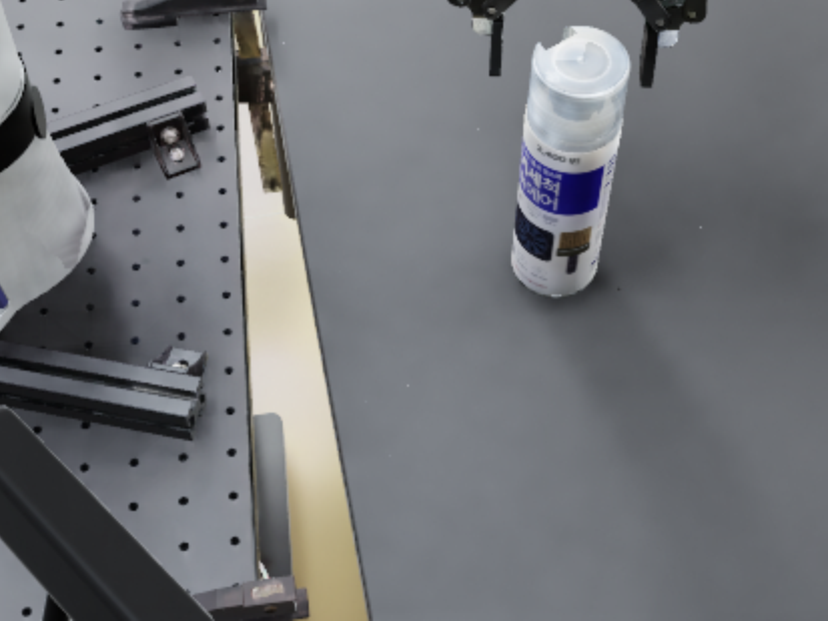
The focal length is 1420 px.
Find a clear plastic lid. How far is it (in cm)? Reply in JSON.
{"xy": [564, 77], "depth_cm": 83.1}
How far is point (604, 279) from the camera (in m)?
1.004
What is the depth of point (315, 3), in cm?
115.4
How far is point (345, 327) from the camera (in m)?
0.972
